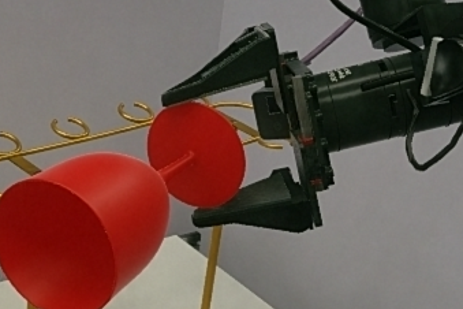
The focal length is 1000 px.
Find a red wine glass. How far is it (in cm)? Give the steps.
Pixel: (99, 229)
Endpoints: (95, 153), (150, 262)
Span in the image = √((150 − 95)² + (262 − 153)²) = 122 px
Real span ≈ 6.9 cm
Distance from the camera = focal length × real span ÷ span in the image = 1000 × 6.9 ÷ 122 = 56.6 cm
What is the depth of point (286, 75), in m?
0.730
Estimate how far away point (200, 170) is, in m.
0.671
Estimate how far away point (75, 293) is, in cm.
57.9
